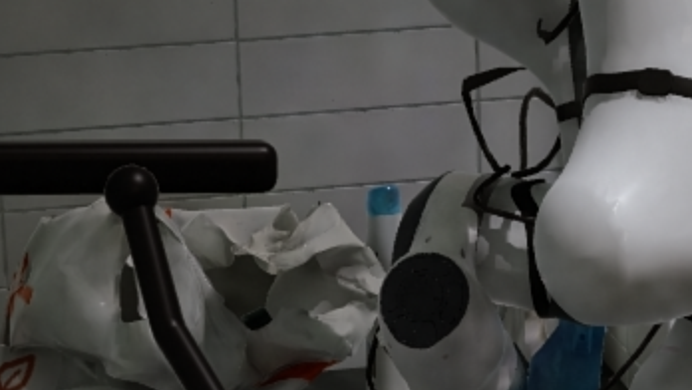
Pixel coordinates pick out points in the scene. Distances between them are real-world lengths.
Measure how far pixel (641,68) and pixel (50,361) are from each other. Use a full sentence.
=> From pixel (641,68) to pixel (50,361) it is 0.74 m.
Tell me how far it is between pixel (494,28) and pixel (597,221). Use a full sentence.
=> Taking depth into account, pixel (494,28) and pixel (597,221) are 0.30 m apart.
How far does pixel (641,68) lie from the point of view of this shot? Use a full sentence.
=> The depth of pixel (641,68) is 1.50 m.
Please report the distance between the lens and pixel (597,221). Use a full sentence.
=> Pixel (597,221) sits 1.47 m from the camera.
